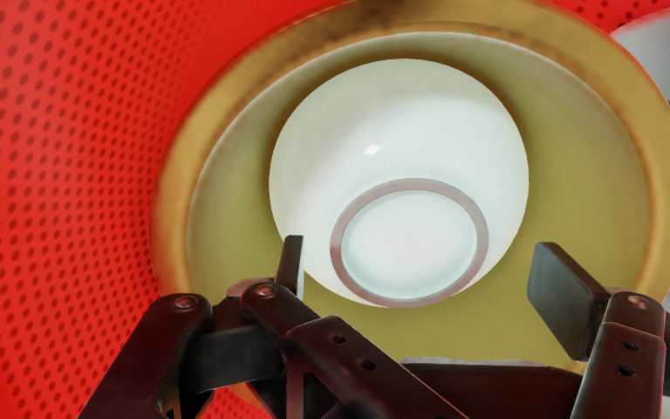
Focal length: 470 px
> In this picture, how far from the camera is the white bowl near <410, 228>? Reply in plain English.
Roughly 7.6 inches.
> How far apart, point to point, are the white bowl near <410, 228> and the surface at <580, 160>? Reply in plain English.
Roughly 3.1 inches.
> How far into the scene is the surface at <181, 197>, counting from the camera? Reply in plain English.
I'd estimate 6.4 inches.
> What's the distance to the surface at <215, 277> from the camera position? Reply in plain English.
Depth: 8.1 inches.
> What is the true 3D distance from the surface at <181, 197> to the surface at <488, 213>? Reply in plain English.
Approximately 4.7 inches.
